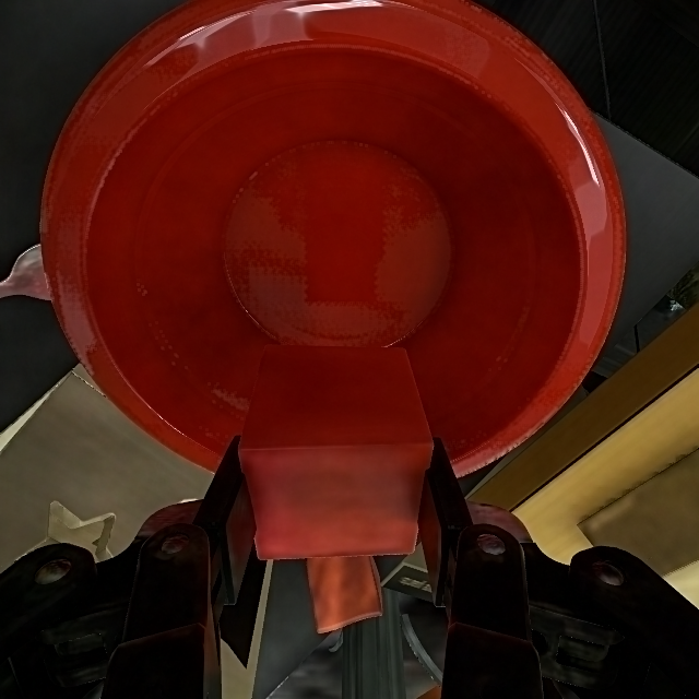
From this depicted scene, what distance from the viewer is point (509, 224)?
0.476ft

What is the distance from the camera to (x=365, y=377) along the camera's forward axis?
0.127m

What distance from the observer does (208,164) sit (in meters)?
0.141

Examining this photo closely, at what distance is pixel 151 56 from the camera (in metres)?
0.099

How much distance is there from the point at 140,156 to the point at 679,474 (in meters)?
0.249

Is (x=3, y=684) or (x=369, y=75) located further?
(x=369, y=75)

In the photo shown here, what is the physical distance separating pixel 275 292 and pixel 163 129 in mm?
84

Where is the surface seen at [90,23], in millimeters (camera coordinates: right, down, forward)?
(-81, -101, 139)

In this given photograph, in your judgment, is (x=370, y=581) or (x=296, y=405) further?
(x=370, y=581)

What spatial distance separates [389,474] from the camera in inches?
4.27

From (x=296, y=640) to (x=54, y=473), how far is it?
11.62 inches

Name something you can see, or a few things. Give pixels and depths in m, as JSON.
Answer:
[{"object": "red block", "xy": [310, 438], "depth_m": 0.104}]

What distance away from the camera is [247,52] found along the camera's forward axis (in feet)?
0.323

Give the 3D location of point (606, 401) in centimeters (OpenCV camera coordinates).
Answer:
(12.0, 2.4, 20.8)

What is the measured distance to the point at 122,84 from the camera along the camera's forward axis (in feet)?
0.335

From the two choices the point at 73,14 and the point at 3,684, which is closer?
the point at 3,684

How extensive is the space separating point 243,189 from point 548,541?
238mm

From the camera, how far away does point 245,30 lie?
0.096m
